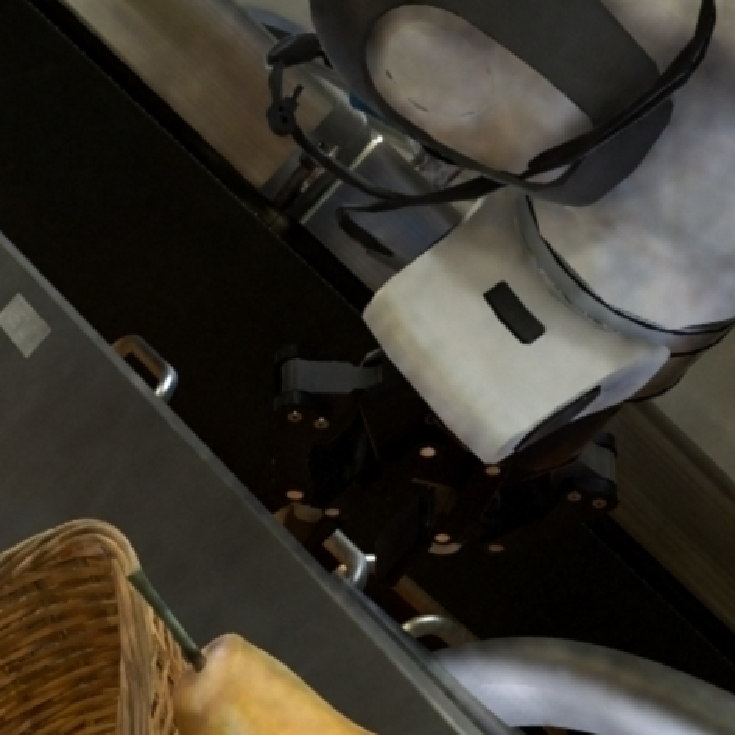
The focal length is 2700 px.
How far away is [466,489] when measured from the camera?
946mm

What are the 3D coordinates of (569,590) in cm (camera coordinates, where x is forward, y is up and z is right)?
(158.3, -13.1, 11.8)

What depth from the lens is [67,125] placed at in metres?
1.436

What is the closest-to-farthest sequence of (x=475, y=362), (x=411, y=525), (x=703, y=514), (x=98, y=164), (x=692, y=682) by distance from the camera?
(x=692, y=682) → (x=475, y=362) → (x=411, y=525) → (x=98, y=164) → (x=703, y=514)

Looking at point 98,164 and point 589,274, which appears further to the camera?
point 98,164

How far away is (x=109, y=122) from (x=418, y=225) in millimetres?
186

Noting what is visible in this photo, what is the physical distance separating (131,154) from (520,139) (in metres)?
0.703

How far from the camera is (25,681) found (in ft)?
2.553

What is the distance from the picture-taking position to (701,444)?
2460 millimetres

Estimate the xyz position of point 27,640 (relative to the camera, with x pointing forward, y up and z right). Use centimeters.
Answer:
(77.4, -7.8, -9.7)

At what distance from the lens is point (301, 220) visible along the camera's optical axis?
1.493 meters

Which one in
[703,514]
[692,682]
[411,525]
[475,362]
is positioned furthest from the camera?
[703,514]

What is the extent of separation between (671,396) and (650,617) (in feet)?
3.195

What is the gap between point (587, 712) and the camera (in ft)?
2.561

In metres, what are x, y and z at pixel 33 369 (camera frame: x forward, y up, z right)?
(1.081, -0.001, -0.133)

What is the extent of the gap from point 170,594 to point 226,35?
673mm

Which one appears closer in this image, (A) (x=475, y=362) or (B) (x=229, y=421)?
(A) (x=475, y=362)

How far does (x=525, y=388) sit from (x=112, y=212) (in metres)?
0.672

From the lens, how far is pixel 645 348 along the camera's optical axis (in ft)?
2.721

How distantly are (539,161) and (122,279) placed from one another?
2.344ft

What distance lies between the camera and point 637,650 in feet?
5.266

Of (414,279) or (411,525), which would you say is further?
(411,525)

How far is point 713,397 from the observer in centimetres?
250.1
